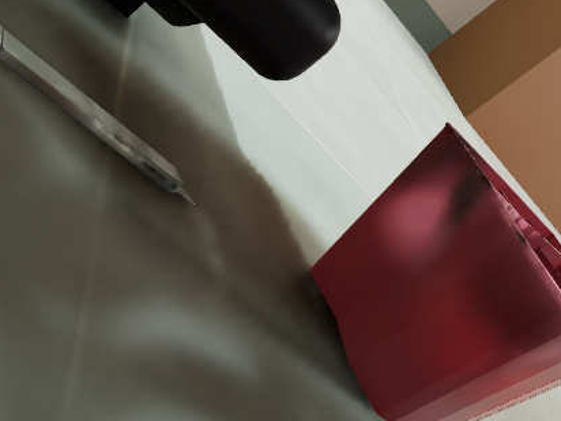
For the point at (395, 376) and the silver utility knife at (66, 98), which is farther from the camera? point at (395, 376)
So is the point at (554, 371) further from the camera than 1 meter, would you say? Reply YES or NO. NO
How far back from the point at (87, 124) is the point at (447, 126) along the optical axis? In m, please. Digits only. 0.103
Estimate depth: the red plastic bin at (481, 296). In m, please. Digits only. 0.494
